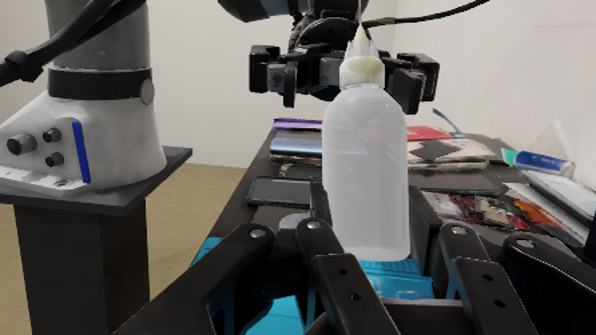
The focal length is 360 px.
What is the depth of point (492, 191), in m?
0.518
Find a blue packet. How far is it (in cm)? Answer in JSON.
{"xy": [545, 164], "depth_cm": 56.0}
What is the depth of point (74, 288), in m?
0.478
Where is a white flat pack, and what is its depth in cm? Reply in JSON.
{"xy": [583, 199], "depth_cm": 45.5}
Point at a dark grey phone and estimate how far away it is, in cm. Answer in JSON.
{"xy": [275, 192], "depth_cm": 47.0}
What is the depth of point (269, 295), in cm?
11.2
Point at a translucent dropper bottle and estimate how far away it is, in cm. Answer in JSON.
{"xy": [377, 199], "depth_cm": 13.9}
